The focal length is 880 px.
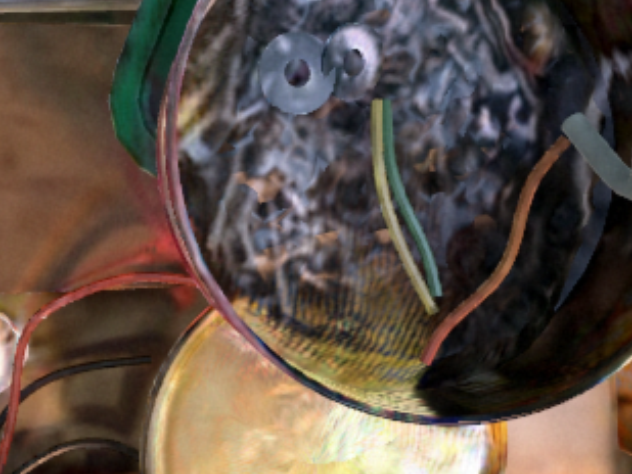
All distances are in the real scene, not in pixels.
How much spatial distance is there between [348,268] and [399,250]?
19mm

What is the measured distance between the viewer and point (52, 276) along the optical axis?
314 mm

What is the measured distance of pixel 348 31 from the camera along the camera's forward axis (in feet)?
0.72

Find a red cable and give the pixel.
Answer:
(15, 370)

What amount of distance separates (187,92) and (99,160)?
10.0 centimetres

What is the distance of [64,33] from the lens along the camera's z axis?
0.32 metres

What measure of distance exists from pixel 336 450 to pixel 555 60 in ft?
0.54

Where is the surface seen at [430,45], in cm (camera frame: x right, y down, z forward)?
(3.0, -5.1, 24.8)

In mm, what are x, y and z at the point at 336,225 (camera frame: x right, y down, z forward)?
(5, -3, 240)

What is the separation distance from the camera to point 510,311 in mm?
262

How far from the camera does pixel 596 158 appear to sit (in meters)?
0.21

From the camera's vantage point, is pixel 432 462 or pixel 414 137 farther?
pixel 432 462

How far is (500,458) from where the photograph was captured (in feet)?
1.19

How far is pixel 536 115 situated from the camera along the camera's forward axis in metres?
0.27

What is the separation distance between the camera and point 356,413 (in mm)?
347

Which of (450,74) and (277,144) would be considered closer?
(277,144)

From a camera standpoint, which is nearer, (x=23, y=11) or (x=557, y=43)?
(x=557, y=43)

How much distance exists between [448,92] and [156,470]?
0.562ft
